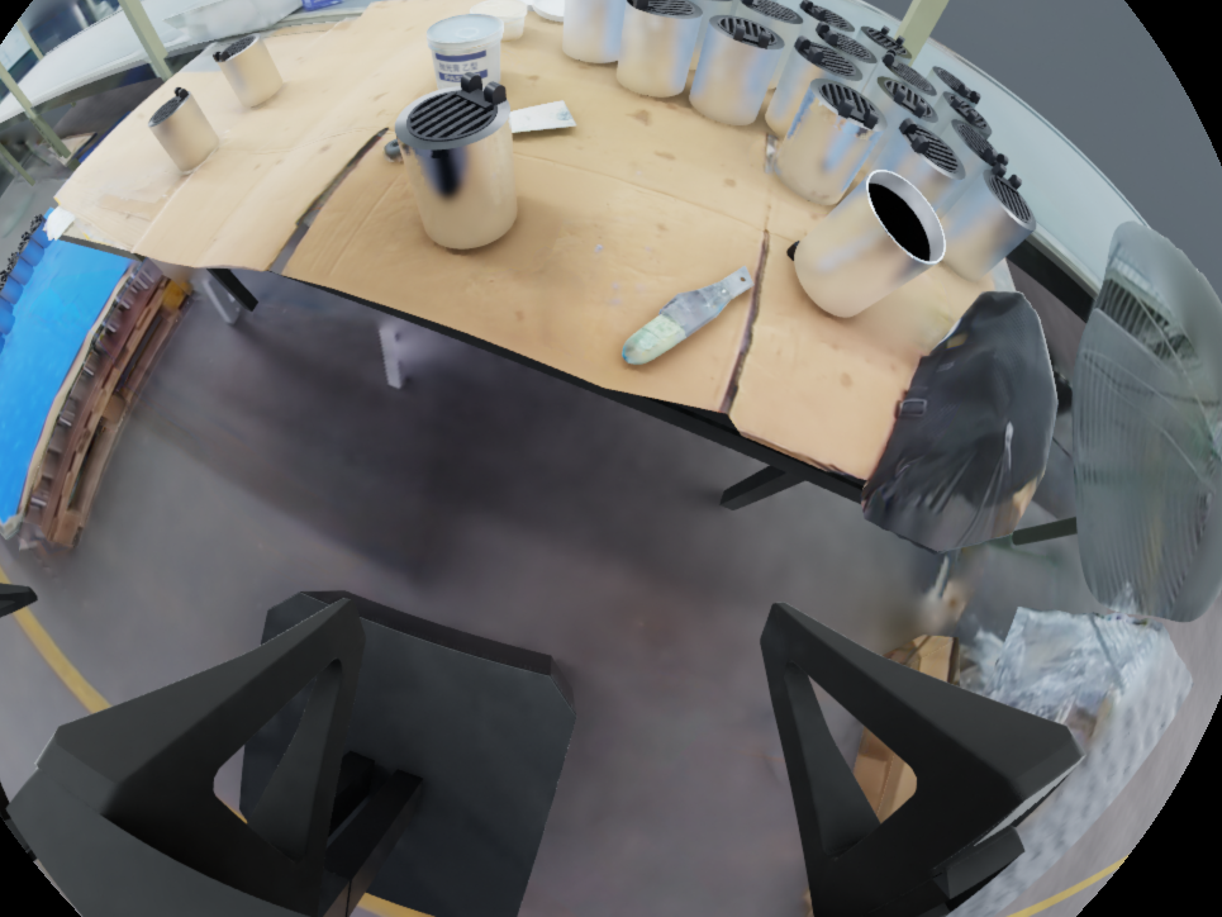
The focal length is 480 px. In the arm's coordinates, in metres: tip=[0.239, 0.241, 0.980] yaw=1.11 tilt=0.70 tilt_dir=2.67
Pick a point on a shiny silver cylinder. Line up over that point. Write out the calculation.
Shiny silver cylinder: at (461, 177)
Spot straight below the gripper: (556, 580)
Error right in the picture ≈ -0.072 m
Error up in the picture ≈ 0.267 m
Picture right, in the arm's axes = (cos(yaw), sin(yaw)) = (cos(1.11), sin(1.11)) = (0.445, 0.896)
Picture up, in the arm's axes = (-sin(yaw), cos(yaw)) = (-0.896, 0.445)
Move = error right · picture right + error up · picture up = -0.072 · (0.445, 0.896) + 0.267 · (-0.896, 0.445) = (-0.271, 0.054) m
New position = tip + move = (0.239, 0.241) + (-0.271, 0.054) = (-0.032, 0.295) m
Length of the move = √((-0.271)² + 0.054²) = 0.276 m
Lined up before moving (within 0.02 m)? 0.276 ≥ 0.02, so no
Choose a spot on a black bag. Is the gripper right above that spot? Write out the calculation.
Black bag: at (959, 414)
Spot straight below the gripper: (556, 580)
Error right in the picture ≈ 0.305 m
Error up in the picture ≈ 0.110 m
Picture right, in the arm's axes = (cos(yaw), sin(yaw)) = (cos(1.11), sin(1.11)) = (0.445, 0.896)
Picture up, in the arm's axes = (-sin(yaw), cos(yaw)) = (-0.896, 0.445)
Move = error right · picture right + error up · picture up = 0.305 · (0.445, 0.896) + 0.110 · (-0.896, 0.445) = (0.037, 0.322) m
New position = tip + move = (0.239, 0.241) + (0.037, 0.322) = (0.276, 0.563) m
Length of the move = √(0.037² + 0.322²) = 0.324 m
Lined up (within 0.02 m)? 0.324 ≥ 0.02, so no
